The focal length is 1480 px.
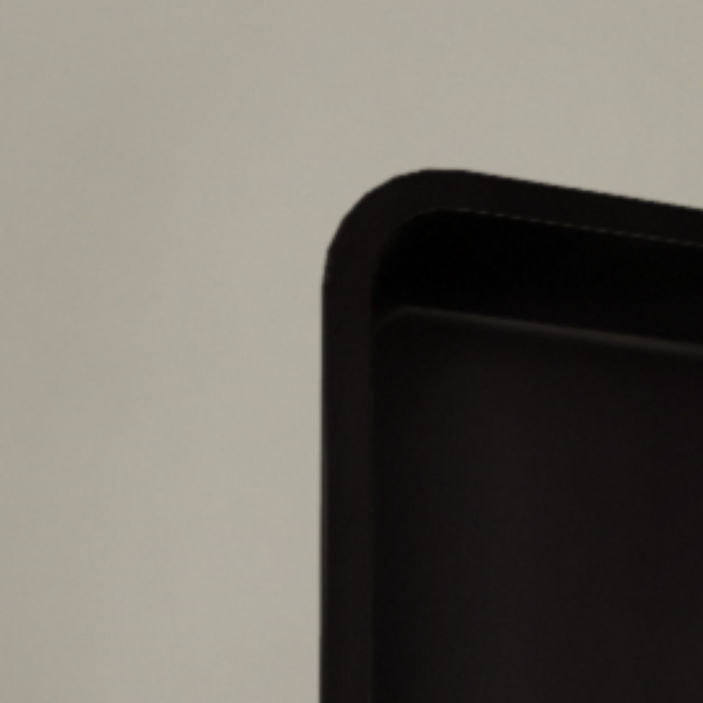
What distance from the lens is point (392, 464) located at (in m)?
0.234

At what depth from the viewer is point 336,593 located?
198mm

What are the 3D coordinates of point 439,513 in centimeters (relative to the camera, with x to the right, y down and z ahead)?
(1.4, 2.6, 23.4)

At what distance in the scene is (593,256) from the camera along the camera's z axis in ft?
0.778

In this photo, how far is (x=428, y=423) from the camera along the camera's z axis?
0.784ft

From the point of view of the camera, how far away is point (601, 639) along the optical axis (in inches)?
9.27

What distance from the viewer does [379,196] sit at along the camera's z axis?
0.727 ft

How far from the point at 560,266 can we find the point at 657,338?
0.096 feet

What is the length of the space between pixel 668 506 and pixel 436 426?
0.043m

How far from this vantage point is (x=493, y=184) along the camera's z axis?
0.229 meters

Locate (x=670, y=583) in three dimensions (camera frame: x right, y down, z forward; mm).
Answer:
(53, 38, 243)

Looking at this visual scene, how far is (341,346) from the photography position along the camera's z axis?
21.1cm

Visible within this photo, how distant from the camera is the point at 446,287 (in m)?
0.241

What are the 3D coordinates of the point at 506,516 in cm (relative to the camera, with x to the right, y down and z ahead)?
(2.5, 2.7, 23.8)
